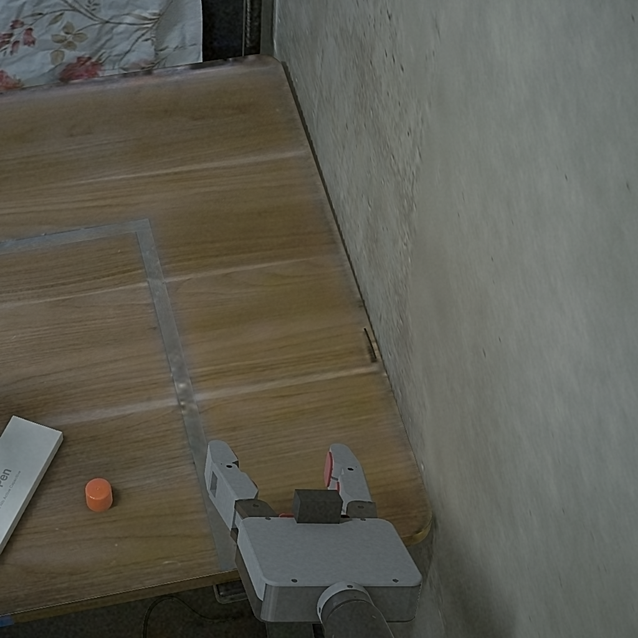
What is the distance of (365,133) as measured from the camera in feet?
5.71

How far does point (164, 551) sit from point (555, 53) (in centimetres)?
75.2

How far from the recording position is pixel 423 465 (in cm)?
170.8

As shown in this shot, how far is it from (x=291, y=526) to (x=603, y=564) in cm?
32.8

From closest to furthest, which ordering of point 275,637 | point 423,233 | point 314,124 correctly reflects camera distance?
point 423,233 < point 314,124 < point 275,637

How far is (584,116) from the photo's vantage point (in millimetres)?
1095

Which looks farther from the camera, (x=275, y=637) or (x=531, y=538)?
(x=275, y=637)

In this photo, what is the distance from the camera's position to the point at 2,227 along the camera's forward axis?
191.0 centimetres

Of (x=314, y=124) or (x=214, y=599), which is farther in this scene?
(x=214, y=599)

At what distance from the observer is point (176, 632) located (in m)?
2.55

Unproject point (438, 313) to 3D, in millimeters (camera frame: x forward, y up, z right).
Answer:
(1555, 5, 117)

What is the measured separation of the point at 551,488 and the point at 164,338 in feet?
2.15

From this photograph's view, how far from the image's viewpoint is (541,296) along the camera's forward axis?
48.96 inches

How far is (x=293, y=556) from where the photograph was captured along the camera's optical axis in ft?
4.50

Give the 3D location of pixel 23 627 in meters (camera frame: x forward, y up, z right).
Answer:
(2.538, -0.492, -0.471)

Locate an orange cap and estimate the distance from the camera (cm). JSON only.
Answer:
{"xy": [96, 486], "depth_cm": 166.9}

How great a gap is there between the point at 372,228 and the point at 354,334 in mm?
134

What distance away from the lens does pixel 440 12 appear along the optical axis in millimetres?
1395
